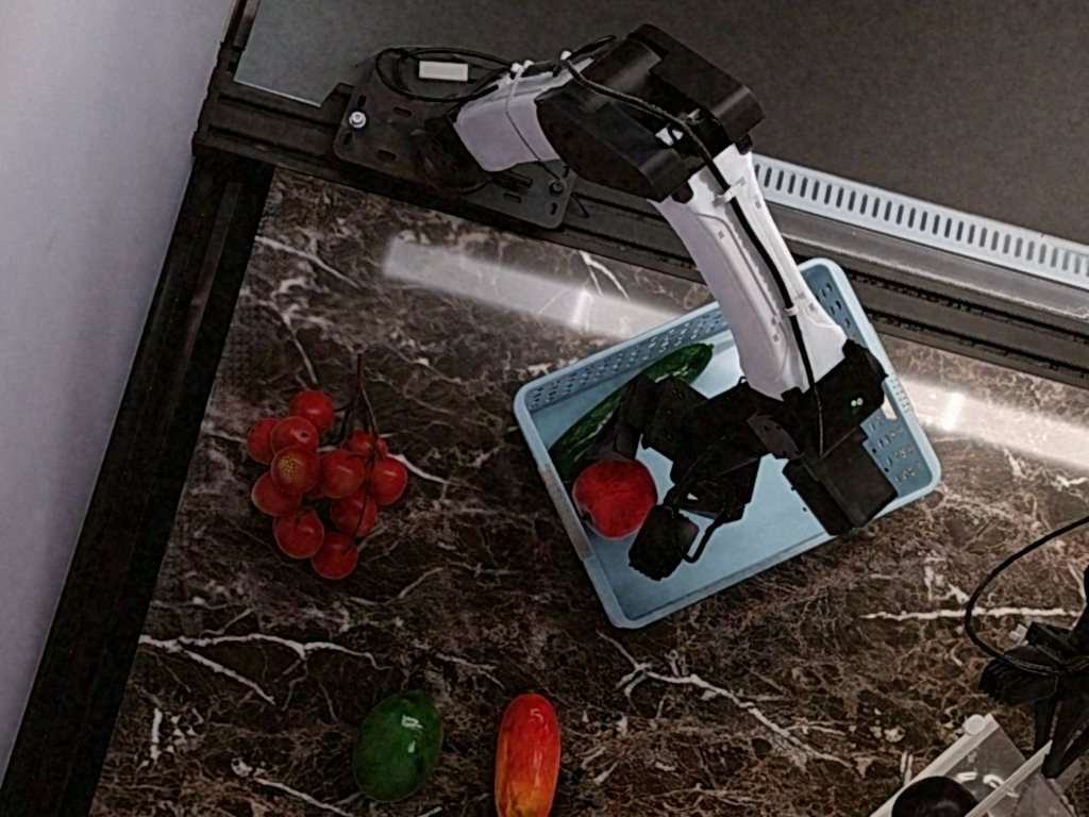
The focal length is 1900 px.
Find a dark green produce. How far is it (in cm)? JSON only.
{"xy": [383, 747], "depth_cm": 144.3}
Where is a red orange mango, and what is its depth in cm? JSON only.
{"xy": [539, 746], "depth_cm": 147.3}
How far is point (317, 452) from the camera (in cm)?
155.2
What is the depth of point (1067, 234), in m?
1.674
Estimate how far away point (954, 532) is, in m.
1.603
